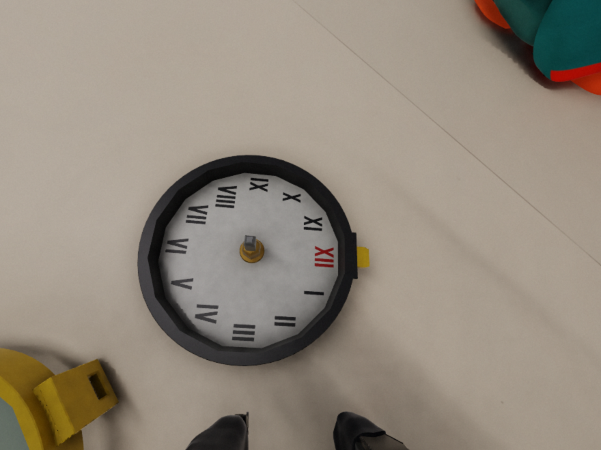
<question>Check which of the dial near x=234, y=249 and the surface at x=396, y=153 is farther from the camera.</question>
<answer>the surface at x=396, y=153</answer>
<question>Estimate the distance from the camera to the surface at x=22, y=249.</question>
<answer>10.2 centimeters</answer>
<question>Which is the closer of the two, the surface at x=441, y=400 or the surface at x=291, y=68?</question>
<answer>the surface at x=441, y=400</answer>
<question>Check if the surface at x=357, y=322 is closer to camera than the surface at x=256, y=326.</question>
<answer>nope</answer>
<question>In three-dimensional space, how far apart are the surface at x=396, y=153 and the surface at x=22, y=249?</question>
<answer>22.3 centimeters</answer>
